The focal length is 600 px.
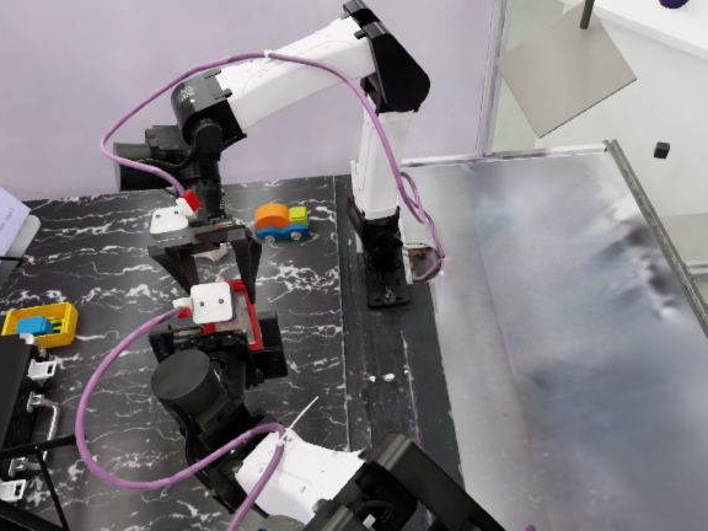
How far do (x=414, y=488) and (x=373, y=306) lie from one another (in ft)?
2.030

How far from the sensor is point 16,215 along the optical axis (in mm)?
550

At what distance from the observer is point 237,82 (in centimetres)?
69.6

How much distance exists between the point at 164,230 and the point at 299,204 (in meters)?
0.545

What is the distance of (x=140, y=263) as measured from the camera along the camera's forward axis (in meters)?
1.108

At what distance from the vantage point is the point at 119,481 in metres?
0.504

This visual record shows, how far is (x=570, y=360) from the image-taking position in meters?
0.920

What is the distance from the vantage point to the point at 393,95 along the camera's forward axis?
2.467 feet

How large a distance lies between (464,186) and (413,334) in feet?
1.208

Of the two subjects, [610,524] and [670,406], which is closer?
[610,524]

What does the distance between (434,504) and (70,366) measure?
774 mm

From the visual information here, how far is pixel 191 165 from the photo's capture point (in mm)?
743

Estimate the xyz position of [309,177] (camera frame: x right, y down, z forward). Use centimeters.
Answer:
(-9.1, -18.0, 123.2)

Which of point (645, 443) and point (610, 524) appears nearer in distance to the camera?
point (610, 524)

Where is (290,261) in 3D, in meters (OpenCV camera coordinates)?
(-0.114, -0.008, 1.089)

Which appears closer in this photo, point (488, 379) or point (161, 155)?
point (161, 155)

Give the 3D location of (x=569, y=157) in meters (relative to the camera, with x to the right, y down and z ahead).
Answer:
(0.449, -0.224, 1.223)

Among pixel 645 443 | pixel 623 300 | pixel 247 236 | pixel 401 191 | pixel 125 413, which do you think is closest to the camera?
pixel 401 191

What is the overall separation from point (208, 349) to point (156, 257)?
13.0 cm

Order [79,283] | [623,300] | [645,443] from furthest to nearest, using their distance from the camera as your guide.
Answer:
1. [79,283]
2. [623,300]
3. [645,443]

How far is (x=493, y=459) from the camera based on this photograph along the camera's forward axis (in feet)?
2.721

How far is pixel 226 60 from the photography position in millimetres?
729

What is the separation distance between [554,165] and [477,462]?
66.2 cm
